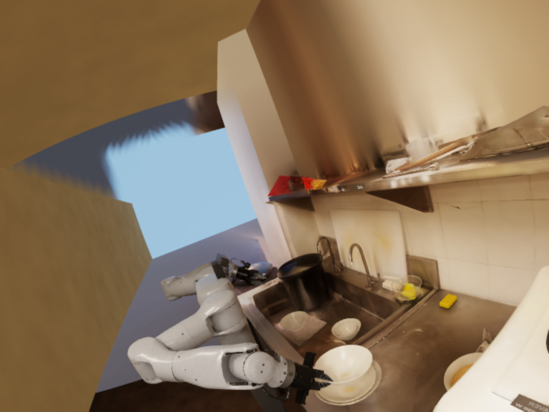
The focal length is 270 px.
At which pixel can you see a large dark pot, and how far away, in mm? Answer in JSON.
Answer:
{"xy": [314, 281], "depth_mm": 1532}

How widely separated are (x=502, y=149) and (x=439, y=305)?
706 mm

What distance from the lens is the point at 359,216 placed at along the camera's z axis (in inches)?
54.71

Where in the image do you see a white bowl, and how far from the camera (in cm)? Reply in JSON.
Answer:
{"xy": [360, 359], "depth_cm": 69.5}

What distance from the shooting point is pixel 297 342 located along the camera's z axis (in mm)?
1271

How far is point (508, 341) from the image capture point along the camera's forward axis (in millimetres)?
196

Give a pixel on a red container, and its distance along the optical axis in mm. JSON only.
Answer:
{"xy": [282, 182], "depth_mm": 1548}

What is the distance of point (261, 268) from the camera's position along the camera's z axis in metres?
2.178

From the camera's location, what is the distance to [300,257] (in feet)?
5.928

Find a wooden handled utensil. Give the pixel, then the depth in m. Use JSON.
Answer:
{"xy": [434, 156], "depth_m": 0.621}

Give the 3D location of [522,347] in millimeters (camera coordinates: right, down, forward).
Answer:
(282, 161, 178)

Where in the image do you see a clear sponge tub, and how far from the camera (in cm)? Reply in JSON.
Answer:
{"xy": [404, 295], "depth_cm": 101.1}

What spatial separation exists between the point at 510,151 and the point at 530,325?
427 mm

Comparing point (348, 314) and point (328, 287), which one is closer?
point (348, 314)

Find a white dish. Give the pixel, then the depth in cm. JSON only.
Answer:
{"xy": [347, 337], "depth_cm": 111.6}

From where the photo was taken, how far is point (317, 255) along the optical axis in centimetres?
170.2

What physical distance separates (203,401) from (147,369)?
1831 millimetres

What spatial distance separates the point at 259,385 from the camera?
1.613 ft

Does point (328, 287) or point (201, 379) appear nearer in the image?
point (201, 379)

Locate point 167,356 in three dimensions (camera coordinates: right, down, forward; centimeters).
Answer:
(-26.4, 37.2, 55.1)

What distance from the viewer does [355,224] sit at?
1441mm

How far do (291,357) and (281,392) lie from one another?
1127mm

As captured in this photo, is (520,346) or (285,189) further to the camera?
(285,189)
